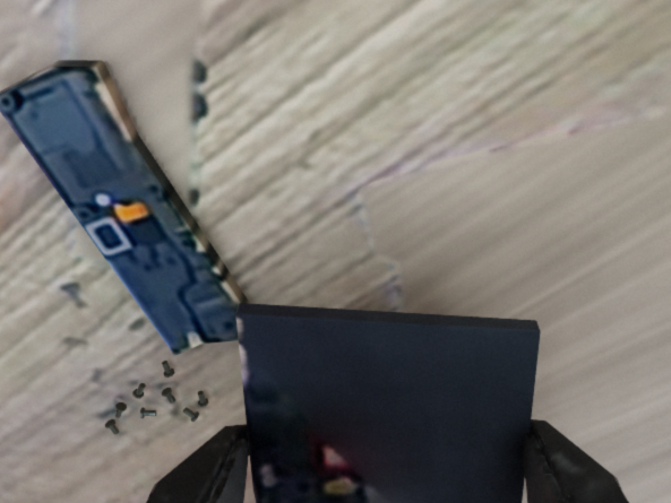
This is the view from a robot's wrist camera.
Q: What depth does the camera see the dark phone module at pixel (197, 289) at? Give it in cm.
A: About 15.4 centimetres from the camera.
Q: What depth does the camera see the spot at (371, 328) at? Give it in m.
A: Looks like 0.102 metres.
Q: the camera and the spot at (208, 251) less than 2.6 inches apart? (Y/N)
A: N.
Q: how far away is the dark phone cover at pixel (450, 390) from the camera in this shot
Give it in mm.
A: About 108 millimetres.
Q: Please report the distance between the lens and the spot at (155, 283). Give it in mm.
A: Estimated at 154 millimetres.
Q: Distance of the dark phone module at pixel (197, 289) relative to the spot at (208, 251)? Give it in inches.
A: Just about 0.4 inches.
